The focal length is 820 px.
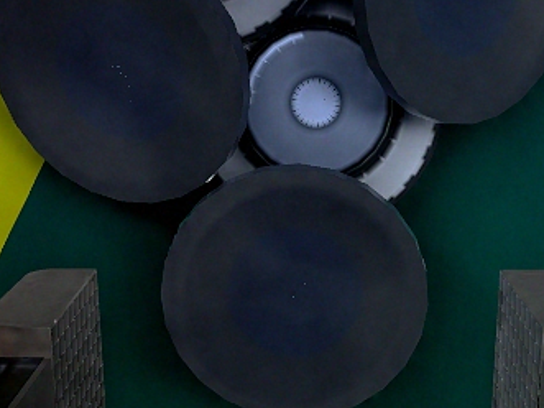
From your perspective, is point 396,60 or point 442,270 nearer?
point 396,60

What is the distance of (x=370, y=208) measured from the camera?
12.0 cm

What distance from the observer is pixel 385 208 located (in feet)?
0.393

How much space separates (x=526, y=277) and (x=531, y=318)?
1.2 centimetres

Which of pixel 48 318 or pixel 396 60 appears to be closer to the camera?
pixel 48 318

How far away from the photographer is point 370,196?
119 mm

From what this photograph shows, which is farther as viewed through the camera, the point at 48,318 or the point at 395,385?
the point at 395,385

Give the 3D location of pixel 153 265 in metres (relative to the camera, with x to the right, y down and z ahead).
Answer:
(-0.020, 0.010, 0.138)

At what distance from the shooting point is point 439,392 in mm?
137

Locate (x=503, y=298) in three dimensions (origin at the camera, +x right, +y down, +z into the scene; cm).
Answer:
(2.6, 1.1, 9.3)

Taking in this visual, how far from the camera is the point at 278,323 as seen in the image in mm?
129

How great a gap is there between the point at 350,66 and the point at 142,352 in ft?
0.193

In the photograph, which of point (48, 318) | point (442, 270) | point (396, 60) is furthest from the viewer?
point (442, 270)

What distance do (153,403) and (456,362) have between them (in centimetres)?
5.2

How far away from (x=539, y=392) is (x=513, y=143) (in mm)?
63

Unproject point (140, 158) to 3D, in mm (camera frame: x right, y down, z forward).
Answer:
(-20, -7, 128)

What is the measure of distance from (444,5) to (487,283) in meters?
0.047

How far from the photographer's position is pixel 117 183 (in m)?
0.129

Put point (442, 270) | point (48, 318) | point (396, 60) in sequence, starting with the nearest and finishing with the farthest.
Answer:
point (48, 318) < point (396, 60) < point (442, 270)

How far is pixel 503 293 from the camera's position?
9.3 cm

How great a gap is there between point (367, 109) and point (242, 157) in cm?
2.1

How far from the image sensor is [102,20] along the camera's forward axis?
0.393ft

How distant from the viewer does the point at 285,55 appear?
4.86 inches
